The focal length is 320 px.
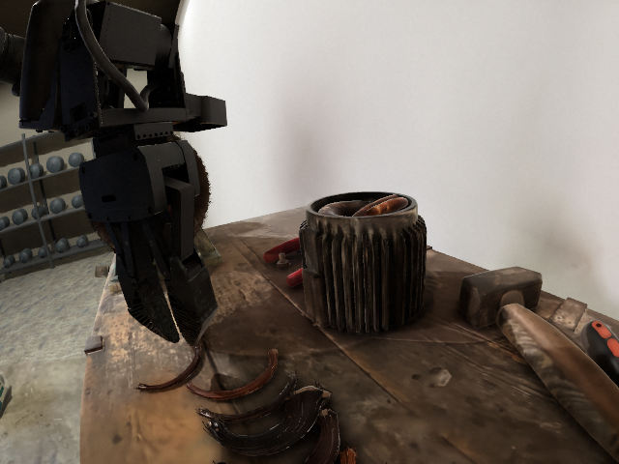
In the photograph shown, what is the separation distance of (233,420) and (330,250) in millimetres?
172

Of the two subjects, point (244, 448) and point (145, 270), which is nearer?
point (244, 448)

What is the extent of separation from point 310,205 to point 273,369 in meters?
0.172

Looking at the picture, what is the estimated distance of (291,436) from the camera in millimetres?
186

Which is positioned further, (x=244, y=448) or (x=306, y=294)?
(x=306, y=294)

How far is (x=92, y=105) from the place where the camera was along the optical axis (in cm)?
14.7

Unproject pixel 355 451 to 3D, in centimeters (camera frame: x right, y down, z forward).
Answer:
(3.0, 14.6, 17.2)

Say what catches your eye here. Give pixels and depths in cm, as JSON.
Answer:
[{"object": "grey finned motor stator", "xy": [364, 278], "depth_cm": 29.2}, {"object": "hammer", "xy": [577, 378], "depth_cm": 15.6}]

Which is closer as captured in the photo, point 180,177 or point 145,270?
point 180,177

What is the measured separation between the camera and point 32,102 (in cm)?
17.3

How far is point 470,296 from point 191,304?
263 millimetres

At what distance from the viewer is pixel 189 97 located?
9.59 inches

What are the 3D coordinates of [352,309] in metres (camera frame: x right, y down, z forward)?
(0.043, 0.078, 0.306)

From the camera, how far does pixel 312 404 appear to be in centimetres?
21.3

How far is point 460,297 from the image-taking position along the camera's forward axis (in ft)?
1.031

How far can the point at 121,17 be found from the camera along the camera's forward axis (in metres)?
0.149

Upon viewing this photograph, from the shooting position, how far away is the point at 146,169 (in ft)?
0.570

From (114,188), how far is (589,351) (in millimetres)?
410
